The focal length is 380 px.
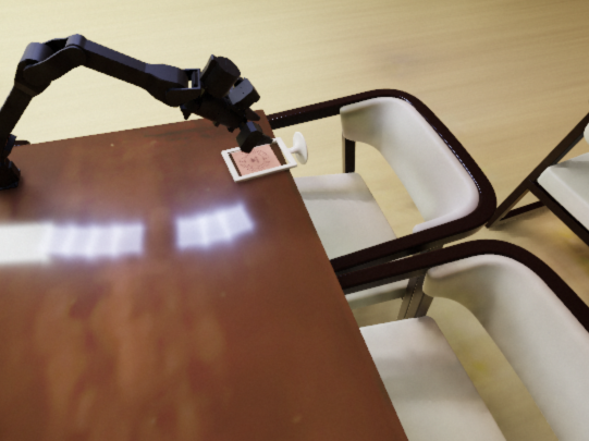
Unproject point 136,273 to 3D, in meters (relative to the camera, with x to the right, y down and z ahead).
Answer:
(-0.331, 0.111, 0.748)

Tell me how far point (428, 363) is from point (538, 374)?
0.271 m

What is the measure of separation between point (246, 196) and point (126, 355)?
1.453 feet

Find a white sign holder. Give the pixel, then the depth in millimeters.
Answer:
(260, 159), 985 millimeters

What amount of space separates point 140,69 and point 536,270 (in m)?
0.931

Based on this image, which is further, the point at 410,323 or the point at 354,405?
the point at 410,323

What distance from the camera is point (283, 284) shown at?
0.768 meters

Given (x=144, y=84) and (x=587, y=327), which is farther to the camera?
(x=587, y=327)

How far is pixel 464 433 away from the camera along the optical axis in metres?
0.955

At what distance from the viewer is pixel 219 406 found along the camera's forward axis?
2.001 ft

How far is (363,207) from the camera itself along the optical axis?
1416mm

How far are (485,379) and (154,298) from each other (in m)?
1.310

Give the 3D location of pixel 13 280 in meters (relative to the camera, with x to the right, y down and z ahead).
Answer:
(-0.578, 0.122, 0.709)

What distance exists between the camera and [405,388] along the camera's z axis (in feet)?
3.289

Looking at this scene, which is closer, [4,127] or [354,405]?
[354,405]

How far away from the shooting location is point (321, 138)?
2284 millimetres

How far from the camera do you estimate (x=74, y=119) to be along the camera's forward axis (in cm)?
222.3

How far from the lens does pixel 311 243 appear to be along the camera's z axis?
2.754ft
